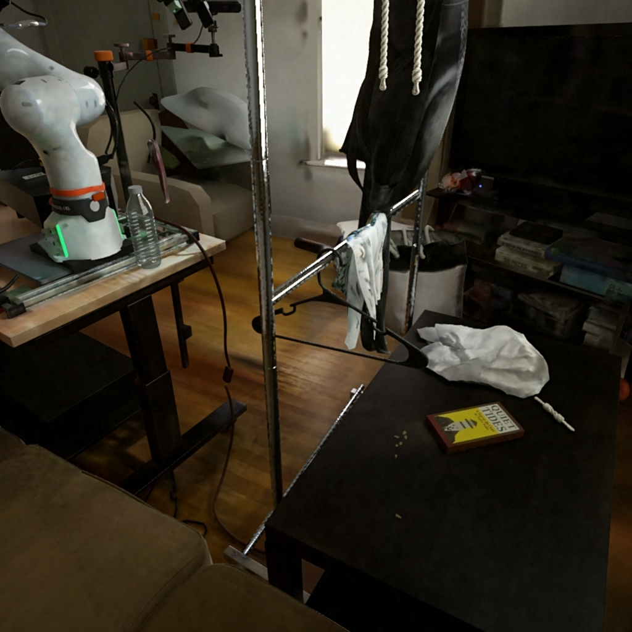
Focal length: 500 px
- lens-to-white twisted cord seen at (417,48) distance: 0.83 meters.
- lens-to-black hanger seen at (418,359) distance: 0.98 meters.
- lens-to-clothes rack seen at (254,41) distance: 0.60 meters.
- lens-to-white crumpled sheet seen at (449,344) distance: 1.41 meters.
